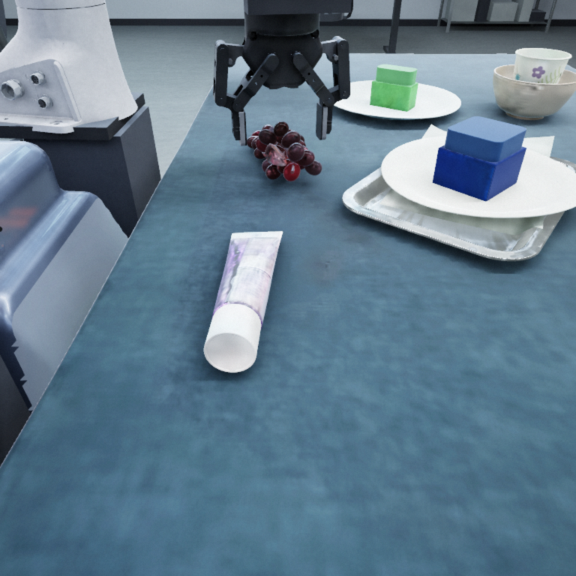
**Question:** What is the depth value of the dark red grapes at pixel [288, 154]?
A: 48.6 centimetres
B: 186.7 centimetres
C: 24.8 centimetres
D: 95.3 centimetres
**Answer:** A: 48.6 centimetres

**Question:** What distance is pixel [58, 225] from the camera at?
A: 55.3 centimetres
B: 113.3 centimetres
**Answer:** A: 55.3 centimetres

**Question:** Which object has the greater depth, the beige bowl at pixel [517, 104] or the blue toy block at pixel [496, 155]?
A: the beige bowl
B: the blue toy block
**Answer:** A: the beige bowl

